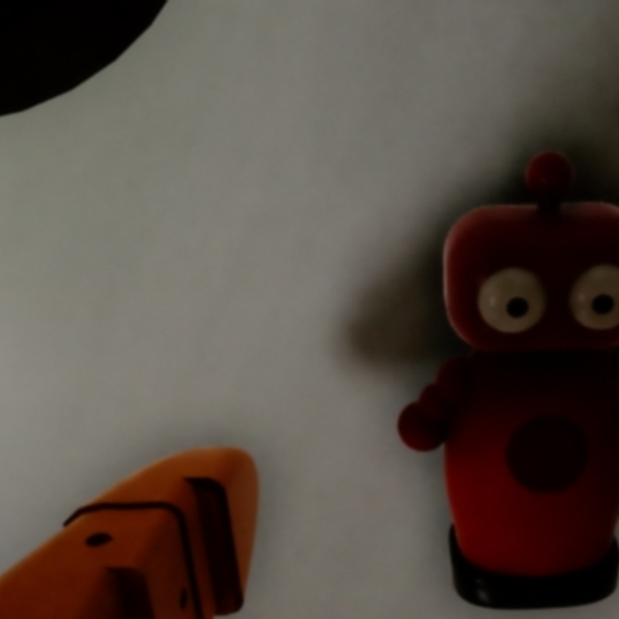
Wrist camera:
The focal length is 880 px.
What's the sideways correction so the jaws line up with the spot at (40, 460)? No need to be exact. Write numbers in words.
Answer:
Left four centimetres.
